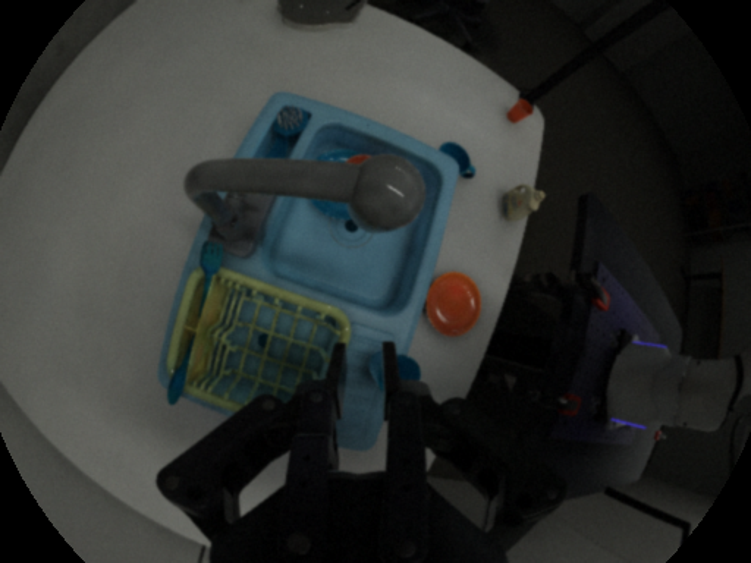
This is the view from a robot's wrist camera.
**Quick one: lateral offset from the jaws to the blue dish brush?
A. right by 9.6 centimetres
B. left by 9.6 centimetres**
B

**Calculate the end-effector-frame translation, excluding approach, that aligns the gripper with the blue toy sink at x=233, y=189.
A. right by 6.2 centimetres, down by 8.8 centimetres
B. left by 6.2 centimetres, up by 8.8 centimetres
C. right by 6.2 centimetres, up by 8.8 centimetres
D. left by 6.2 centimetres, down by 8.8 centimetres**
B

**fingers to the cream toy at x=517, y=201 how far
A. 25.9 centimetres
B. 41.8 centimetres**
B

